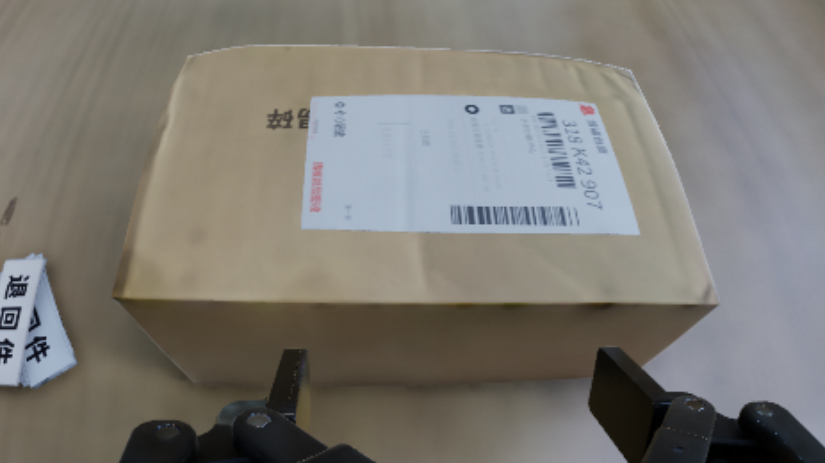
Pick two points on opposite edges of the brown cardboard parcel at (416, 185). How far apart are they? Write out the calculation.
Real size ≈ 16.2 cm
Edges: (416, 48), (416, 384)
Apparent size = 384 - 48 = 336 px
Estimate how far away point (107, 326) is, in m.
0.28
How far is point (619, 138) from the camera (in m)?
0.23
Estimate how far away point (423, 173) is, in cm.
21.0
